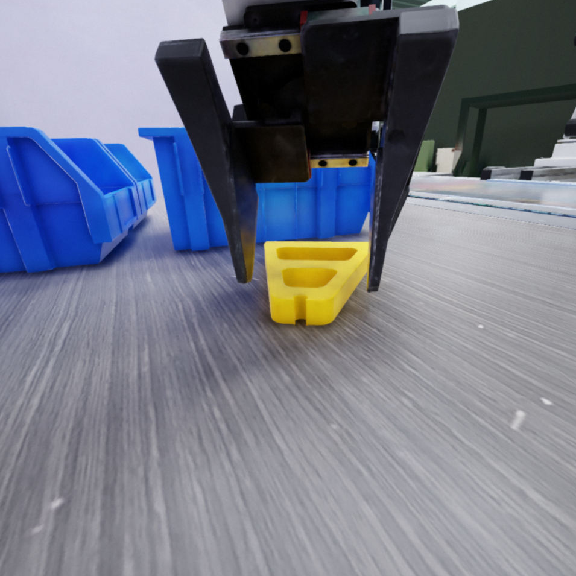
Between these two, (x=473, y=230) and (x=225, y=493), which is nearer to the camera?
(x=225, y=493)

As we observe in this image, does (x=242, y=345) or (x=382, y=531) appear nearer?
(x=382, y=531)

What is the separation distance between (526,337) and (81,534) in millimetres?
188

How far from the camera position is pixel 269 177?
0.734ft

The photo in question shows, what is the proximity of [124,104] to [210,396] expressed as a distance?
875 millimetres

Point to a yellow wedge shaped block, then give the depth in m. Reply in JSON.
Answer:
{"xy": [292, 278], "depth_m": 0.222}

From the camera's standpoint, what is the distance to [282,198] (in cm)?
33.4

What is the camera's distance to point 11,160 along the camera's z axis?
24.1 centimetres

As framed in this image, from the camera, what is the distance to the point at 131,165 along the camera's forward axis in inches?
20.31

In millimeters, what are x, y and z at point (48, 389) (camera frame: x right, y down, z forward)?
(-98, 42, 135)

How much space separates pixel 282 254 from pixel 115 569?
0.220m

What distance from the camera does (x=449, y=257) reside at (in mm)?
279

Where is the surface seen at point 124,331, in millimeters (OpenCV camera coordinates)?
(-89, 24, 179)

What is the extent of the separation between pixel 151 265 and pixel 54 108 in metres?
0.693

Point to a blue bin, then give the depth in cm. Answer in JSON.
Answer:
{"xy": [143, 191], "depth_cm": 43.9}

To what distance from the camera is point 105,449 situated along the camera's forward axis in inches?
4.19

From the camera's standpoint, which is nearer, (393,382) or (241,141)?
(393,382)

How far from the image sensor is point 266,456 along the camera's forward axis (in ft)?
0.332

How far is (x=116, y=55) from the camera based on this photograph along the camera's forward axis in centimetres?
73.0
